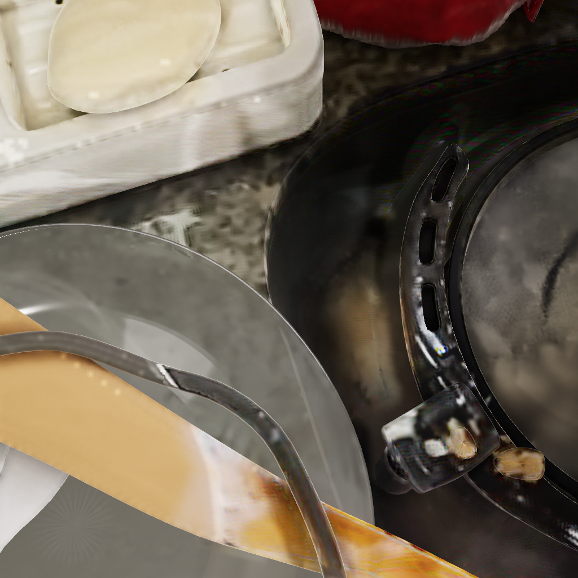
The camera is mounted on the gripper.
far object the point at (232,466) vs the point at (477,196) = point at (477,196)
camera-to-point at (383,394) distance (cm) = 41.8
distance from the point at (275,438) to the point at (383,394) (cm) = 20.2
